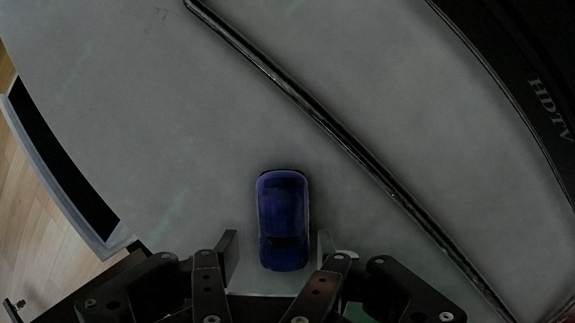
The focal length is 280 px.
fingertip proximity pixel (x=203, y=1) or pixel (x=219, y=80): Pixel (x=219, y=80).
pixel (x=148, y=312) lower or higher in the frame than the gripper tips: Lower.
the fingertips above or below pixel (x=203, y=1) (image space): Below.
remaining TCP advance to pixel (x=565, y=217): 0.010 meters.
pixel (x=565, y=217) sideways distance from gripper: 0.275 meters right.
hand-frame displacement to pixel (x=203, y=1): 0.055 meters left, 0.167 meters up and 0.021 meters forward.
